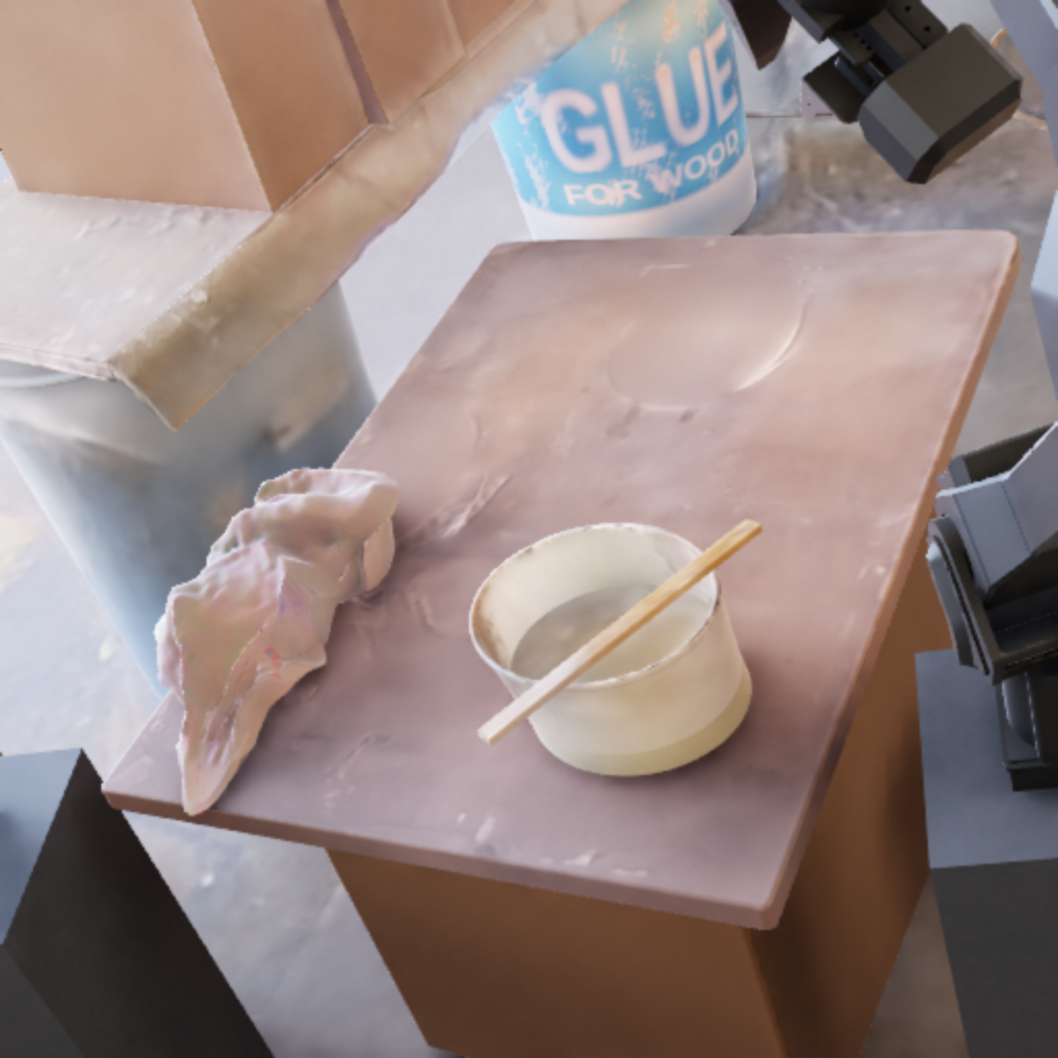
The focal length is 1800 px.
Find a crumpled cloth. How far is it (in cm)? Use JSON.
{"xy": [238, 672], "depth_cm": 101.5}
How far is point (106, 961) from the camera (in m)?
1.044
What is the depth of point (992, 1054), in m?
0.908
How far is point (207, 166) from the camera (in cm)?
132.8
